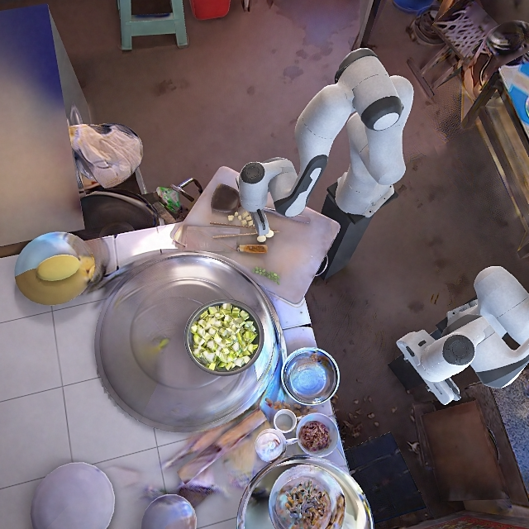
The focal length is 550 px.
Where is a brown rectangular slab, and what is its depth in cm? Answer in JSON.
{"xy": [476, 467], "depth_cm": 201.7}
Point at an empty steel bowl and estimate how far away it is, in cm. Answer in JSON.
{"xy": [303, 374], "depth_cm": 179.3}
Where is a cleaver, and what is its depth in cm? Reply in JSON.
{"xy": [207, 242], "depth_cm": 192.1}
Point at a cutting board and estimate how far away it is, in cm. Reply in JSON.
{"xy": [297, 240], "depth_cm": 194.5}
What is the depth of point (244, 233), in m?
1.945
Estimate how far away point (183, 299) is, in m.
1.779
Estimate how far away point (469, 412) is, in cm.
202.3
